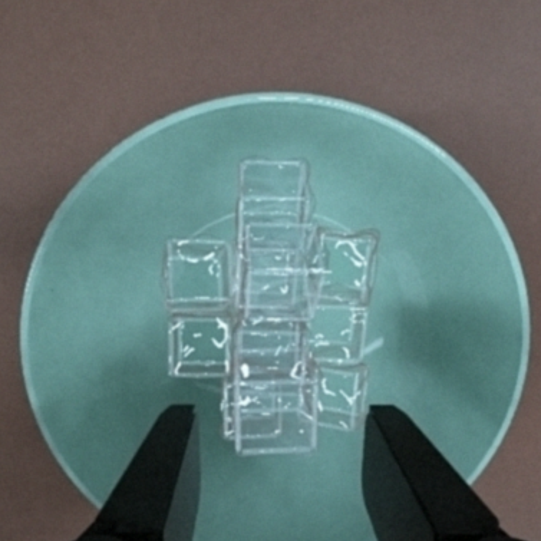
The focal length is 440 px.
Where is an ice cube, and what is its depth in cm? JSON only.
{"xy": [269, 253], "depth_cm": 11.4}
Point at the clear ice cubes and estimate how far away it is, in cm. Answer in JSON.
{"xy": [290, 399], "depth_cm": 10.4}
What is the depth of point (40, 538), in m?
0.204
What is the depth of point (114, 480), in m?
0.136
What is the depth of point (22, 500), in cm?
19.8
